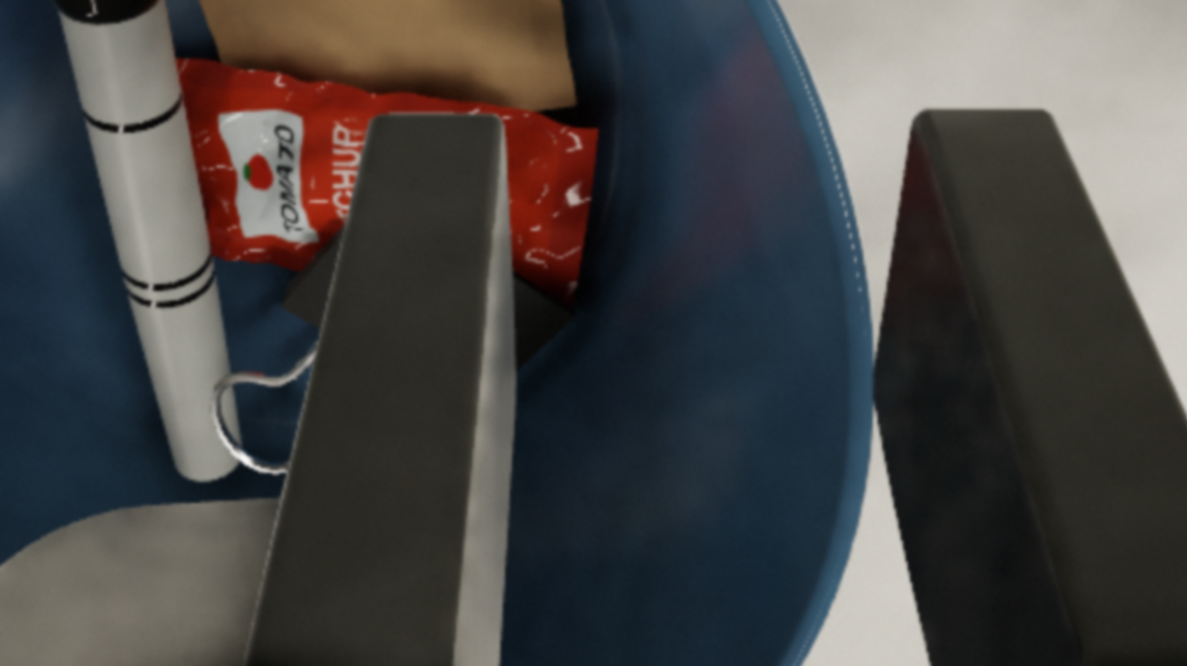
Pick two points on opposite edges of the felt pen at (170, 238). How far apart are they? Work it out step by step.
Actual span ≈ 1.1 cm
Opposite edges: (116, 250), (207, 231)
Span in the image = √((207 - 116)² + (250 - 231)²) = 93 px
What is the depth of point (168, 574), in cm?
5.7
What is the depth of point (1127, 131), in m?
0.183
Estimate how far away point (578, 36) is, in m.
0.187
